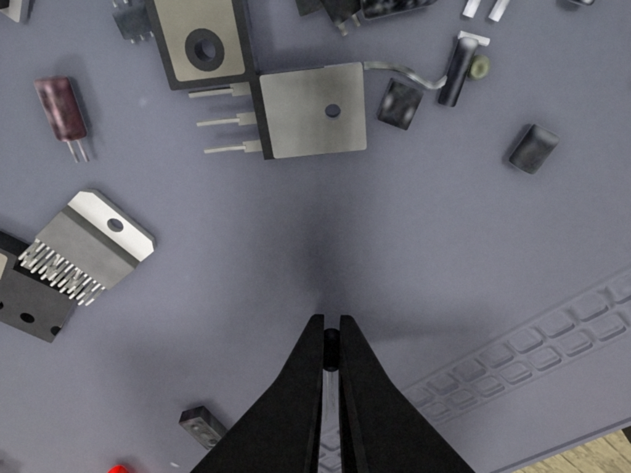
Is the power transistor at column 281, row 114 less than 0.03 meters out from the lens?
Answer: No
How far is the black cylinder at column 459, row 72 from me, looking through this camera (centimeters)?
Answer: It's roughly 7.0 centimeters from the lens.
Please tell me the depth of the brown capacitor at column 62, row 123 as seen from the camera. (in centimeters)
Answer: I'd say 7.5 centimeters.
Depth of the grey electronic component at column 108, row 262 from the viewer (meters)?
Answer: I'd say 0.093 meters.
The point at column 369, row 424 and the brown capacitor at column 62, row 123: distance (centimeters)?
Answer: Approximately 7.6 centimeters.
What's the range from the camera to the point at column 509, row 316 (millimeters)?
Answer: About 106 millimeters from the camera.
